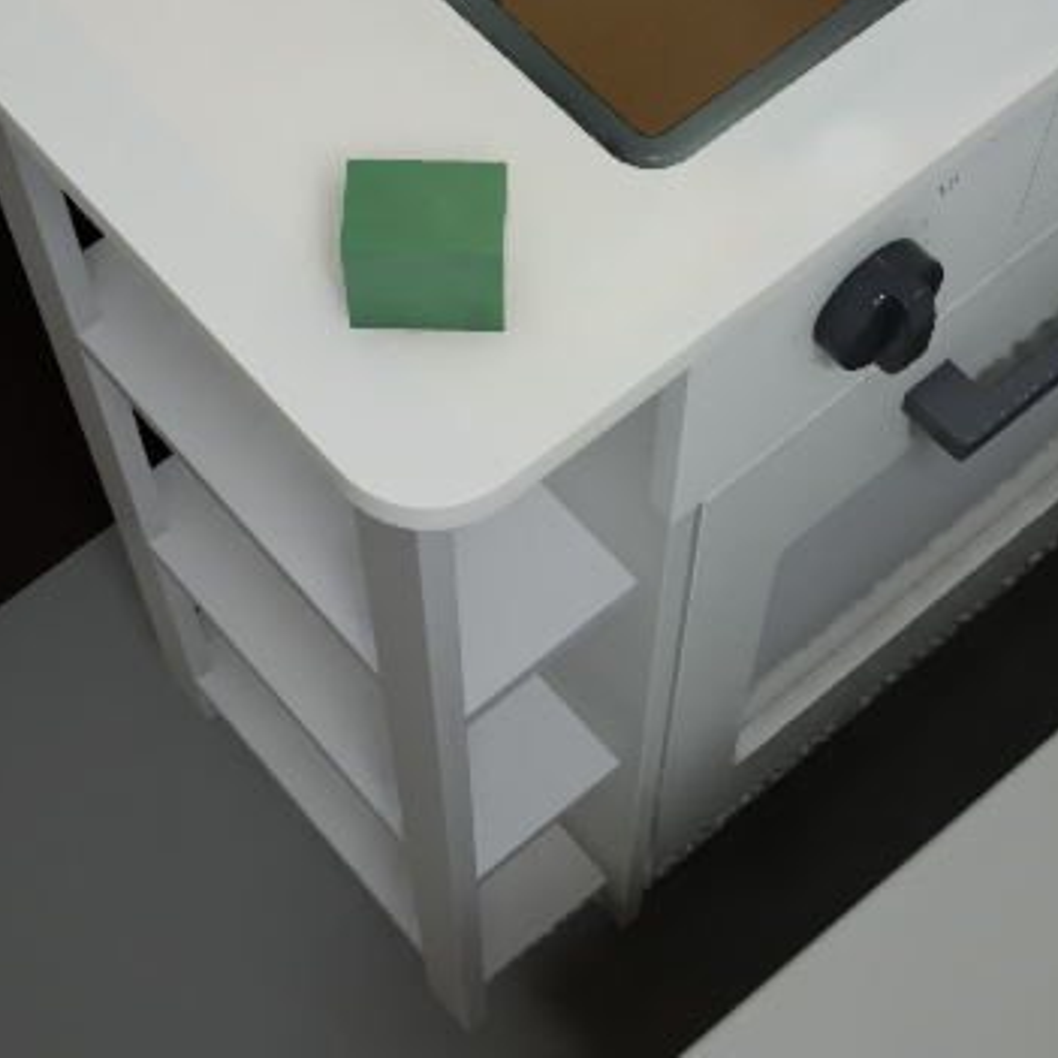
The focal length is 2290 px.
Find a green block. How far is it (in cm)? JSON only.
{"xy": [438, 281], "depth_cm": 54.9}
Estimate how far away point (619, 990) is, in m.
1.043
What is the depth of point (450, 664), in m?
0.670
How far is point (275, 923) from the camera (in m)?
1.070
